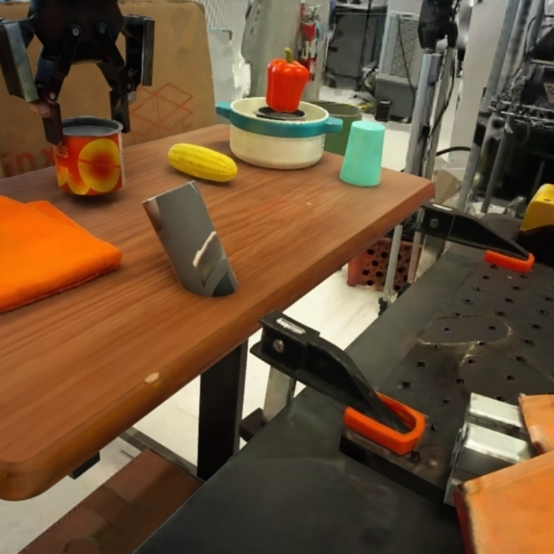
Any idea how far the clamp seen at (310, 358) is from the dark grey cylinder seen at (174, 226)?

15.4 cm.

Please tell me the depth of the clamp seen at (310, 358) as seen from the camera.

32.4 cm.

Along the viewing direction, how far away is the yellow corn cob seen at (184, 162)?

64.2 cm.

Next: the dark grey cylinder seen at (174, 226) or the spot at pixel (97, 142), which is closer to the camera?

The dark grey cylinder seen at (174, 226).

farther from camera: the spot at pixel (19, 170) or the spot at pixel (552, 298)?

The spot at pixel (19, 170).

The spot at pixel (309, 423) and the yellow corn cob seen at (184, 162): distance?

39.8 cm.

